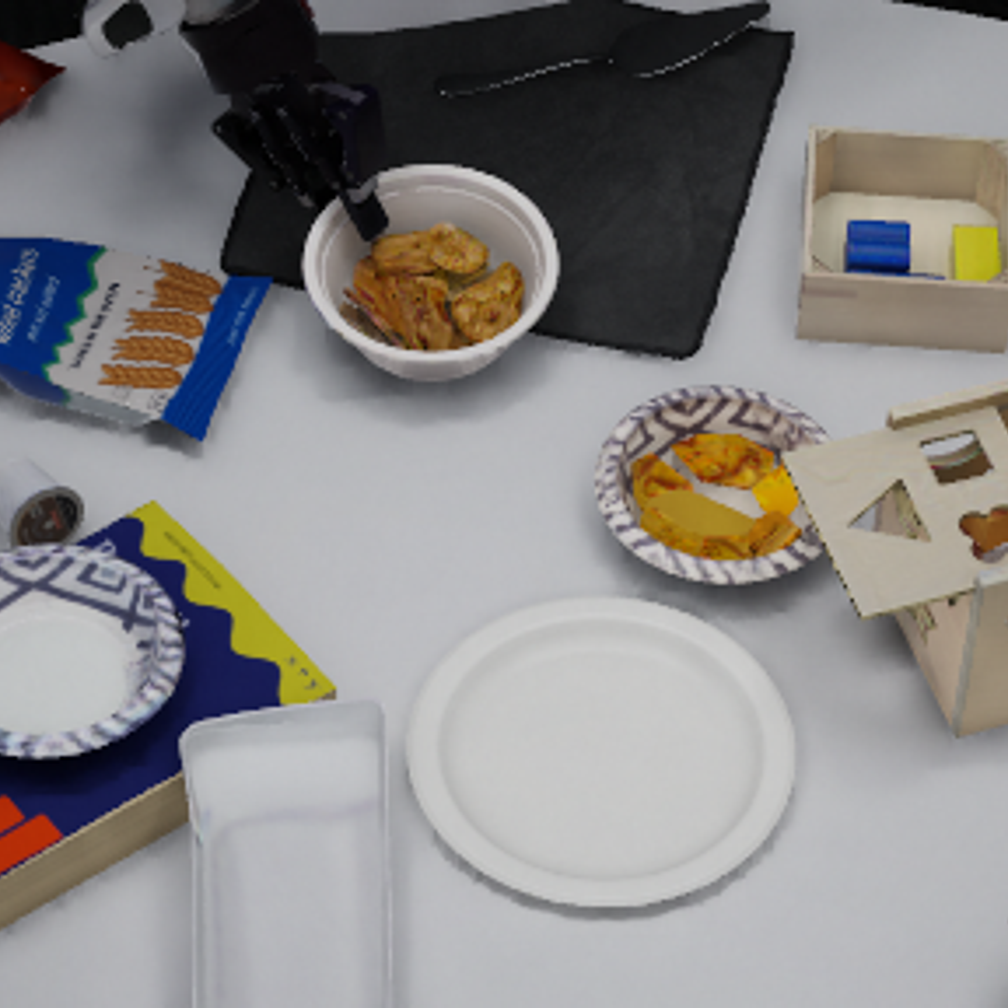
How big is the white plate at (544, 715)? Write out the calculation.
Physical size ≈ 22.2 cm
Edges: (406, 750), (793, 750)
Size in the image = 793 - 406 = 387 px
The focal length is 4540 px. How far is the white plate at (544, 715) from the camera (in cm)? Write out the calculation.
Depth = focal length × physical size / size in the image = 4540 × 22.2 / 387 = 260.4 cm
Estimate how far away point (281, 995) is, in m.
2.477
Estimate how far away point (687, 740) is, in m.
2.620
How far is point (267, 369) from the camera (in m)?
2.792
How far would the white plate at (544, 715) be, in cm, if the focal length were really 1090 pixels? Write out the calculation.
Depth = focal length × physical size / size in the image = 1090 × 22.2 / 387 = 62.5 cm
